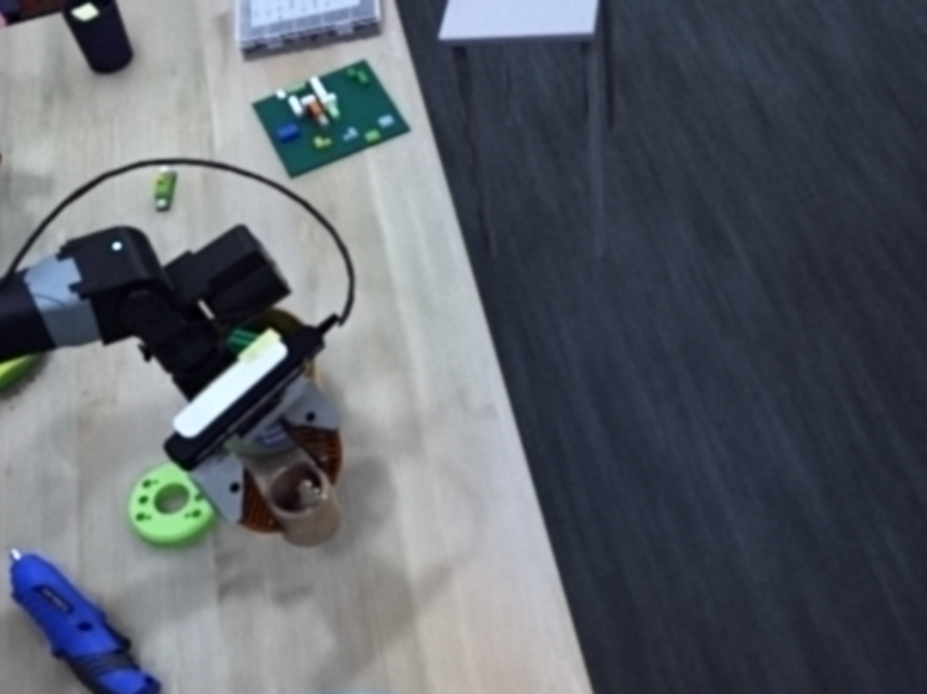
[INFO] width (the green building brick baseplate at (342, 110)): 0.16m
[INFO] straight-line distance the black cup at (106, 29) to the green building brick baseplate at (342, 110): 0.34m
